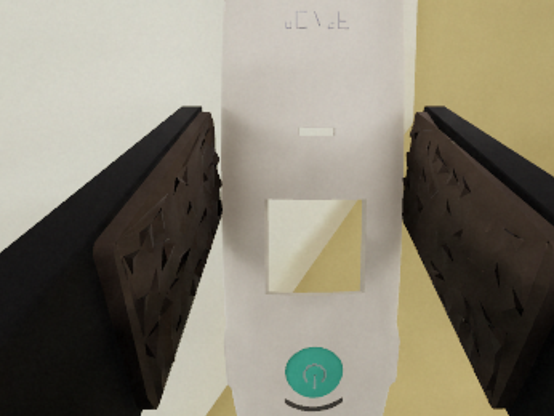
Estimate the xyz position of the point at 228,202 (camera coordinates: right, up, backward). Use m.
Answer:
(-0.010, 0.002, -0.079)

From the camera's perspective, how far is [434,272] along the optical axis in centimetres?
6.3

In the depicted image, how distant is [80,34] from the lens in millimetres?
124

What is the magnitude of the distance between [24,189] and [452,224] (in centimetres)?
13.9

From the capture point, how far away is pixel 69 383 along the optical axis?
0.110 feet

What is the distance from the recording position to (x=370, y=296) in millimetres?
78

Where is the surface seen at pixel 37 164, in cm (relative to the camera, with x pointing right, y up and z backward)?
(-8.1, 1.6, -13.3)

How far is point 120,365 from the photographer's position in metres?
0.043

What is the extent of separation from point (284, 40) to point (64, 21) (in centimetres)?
9.5

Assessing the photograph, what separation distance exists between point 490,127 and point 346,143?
0.082 metres

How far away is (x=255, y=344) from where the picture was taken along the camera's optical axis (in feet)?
0.267

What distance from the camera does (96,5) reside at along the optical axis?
0.399ft

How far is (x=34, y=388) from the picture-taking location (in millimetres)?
29

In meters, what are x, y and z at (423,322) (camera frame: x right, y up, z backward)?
(0.055, -0.041, -0.139)

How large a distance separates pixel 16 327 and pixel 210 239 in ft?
0.148

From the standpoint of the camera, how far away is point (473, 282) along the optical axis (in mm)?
49

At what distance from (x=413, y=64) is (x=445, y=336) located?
9.9 cm

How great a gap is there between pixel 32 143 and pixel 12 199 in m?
0.021
